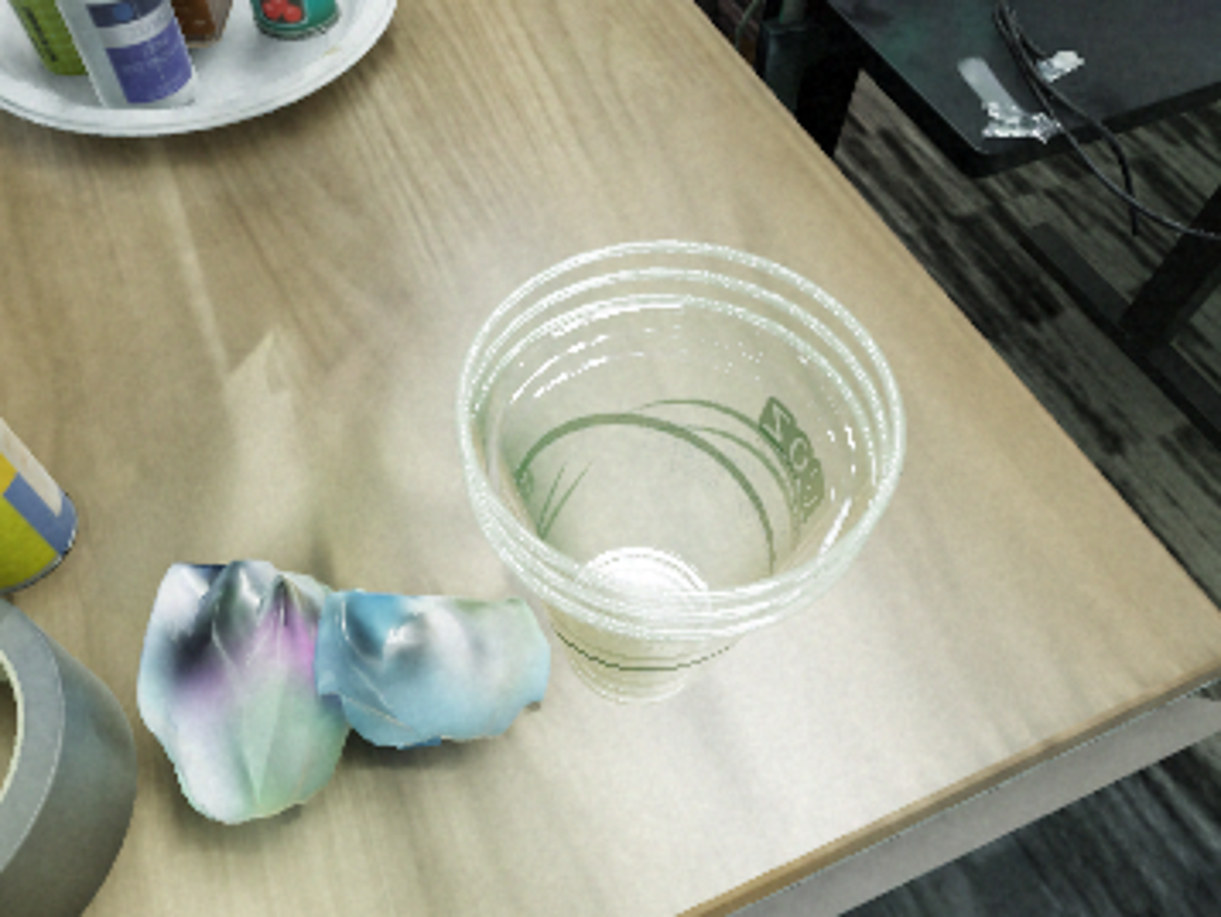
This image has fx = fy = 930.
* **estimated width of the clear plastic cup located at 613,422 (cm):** 9.4
